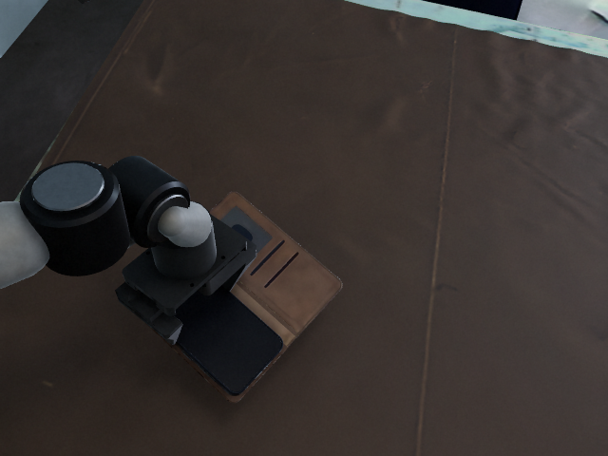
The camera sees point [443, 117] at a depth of 103.3 cm.
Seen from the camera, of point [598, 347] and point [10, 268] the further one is point [598, 347].
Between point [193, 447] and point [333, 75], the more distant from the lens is point [333, 75].
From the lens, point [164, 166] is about 90.8 cm away.
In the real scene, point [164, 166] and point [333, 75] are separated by 34.6 cm, point to point.
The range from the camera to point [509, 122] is 104.3 cm.
